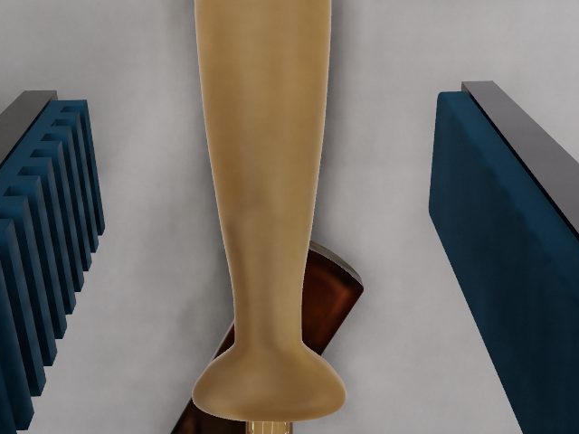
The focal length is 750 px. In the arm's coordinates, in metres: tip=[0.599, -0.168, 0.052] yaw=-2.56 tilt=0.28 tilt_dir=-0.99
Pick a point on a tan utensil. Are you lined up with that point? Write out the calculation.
Tan utensil: at (266, 363)
Going straight down, the gripper lands at: (264, 139)
Offset right in the image ≈ -0.001 m
Offset up in the image ≈ -0.034 m
Image right, in the arm's axes = (cos(yaw), sin(yaw)) = (cos(-2.56), sin(-2.56)) = (-0.836, -0.549)
Image up, in the arm's axes = (-sin(yaw), cos(yaw)) = (0.549, -0.836)
Move = offset right × image right + offset up × image up = -0.001 × (-0.836, -0.549) + (-0.034) × (0.549, -0.836) = (-0.018, 0.029) m
Target = tip + move = (0.599, -0.168) + (-0.018, 0.029) = (0.581, -0.139) m
Length of the move = √((-0.018)² + 0.029²) = 0.034 m
Lined up (within 0.02 m)? 0.034 ≥ 0.02, so no
